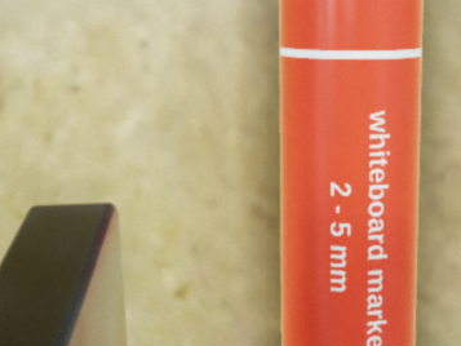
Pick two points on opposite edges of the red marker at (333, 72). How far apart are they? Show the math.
Physical span ≈ 1.7 cm
Opposite edges: (280, 72), (420, 72)
Apparent span = 420 − 280 = 140 px
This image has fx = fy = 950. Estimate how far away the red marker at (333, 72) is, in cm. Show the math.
Depth = focal length × physical span ÷ apparent span = 950 × 1.7 ÷ 140 = 11.5 cm
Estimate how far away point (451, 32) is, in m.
0.13
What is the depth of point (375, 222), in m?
0.11
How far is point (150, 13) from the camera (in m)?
0.13
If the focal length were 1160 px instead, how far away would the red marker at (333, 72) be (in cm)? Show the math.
Depth = focal length × physical span ÷ apparent span = 1160 × 1.7 ÷ 140 = 14.1 cm
